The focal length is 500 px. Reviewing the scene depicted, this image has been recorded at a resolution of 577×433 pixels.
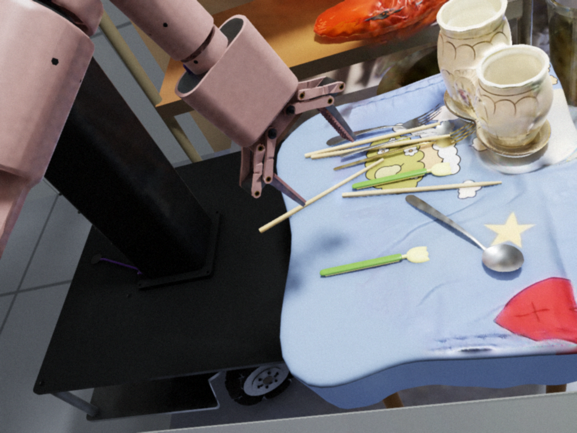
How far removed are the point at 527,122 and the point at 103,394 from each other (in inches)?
40.10

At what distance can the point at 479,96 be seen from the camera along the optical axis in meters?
0.626

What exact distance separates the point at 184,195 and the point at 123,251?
15.9cm

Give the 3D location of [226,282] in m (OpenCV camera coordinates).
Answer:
(-0.122, 0.131, 0.981)

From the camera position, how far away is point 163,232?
917 millimetres

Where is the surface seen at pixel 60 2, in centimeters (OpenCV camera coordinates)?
(-13.0, -12.2, 28.2)

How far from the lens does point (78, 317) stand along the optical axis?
3.476 ft

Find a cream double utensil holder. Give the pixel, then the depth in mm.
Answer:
(525, 98), 590 mm

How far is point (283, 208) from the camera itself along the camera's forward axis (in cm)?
105.7

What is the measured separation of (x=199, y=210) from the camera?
1.042m

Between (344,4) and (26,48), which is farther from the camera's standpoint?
(344,4)

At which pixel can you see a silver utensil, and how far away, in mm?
(446, 127), 745 mm

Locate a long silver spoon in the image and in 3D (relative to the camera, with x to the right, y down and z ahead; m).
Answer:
[492, 254], at (0.243, 0.045, 0.589)

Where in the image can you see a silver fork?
(409,124)

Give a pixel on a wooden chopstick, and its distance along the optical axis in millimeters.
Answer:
(385, 136), 773 millimeters

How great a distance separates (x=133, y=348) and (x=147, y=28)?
723 millimetres

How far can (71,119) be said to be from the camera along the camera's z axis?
72.1 cm

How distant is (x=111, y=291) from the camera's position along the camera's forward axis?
3.527ft

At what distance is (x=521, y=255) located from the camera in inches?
22.32

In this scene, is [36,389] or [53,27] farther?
[36,389]

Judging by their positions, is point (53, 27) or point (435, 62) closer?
point (53, 27)

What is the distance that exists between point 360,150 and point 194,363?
476mm
